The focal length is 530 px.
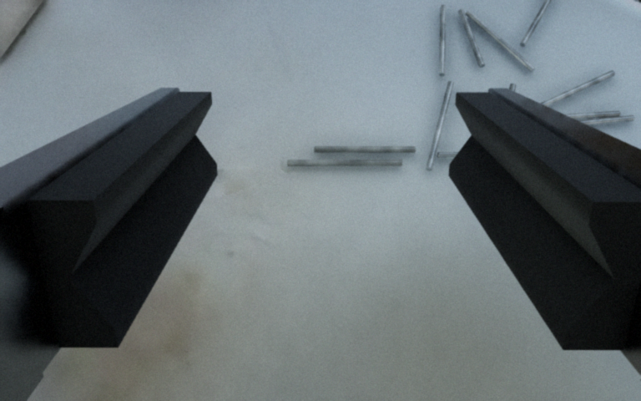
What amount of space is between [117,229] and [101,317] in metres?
0.02

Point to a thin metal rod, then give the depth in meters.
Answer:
[394, 149], 0.233 meters

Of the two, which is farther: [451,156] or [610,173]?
[451,156]

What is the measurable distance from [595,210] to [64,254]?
0.200 feet

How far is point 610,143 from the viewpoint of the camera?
79 millimetres

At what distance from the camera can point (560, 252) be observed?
7.5 centimetres

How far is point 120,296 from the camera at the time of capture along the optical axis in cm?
7.1

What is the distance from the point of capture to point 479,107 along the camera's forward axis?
0.349 feet

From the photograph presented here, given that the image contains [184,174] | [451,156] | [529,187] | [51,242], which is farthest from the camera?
[451,156]

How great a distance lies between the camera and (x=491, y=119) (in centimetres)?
9.6

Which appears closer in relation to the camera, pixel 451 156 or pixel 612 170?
pixel 612 170

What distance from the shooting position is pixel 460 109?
0.12m

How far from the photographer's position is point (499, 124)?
0.304 feet

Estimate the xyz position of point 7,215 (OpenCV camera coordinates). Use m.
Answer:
(-0.033, 0.002, 0.056)

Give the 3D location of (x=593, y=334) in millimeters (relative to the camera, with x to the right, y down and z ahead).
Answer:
(34, 17, 66)

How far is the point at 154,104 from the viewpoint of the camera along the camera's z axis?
10.5 cm
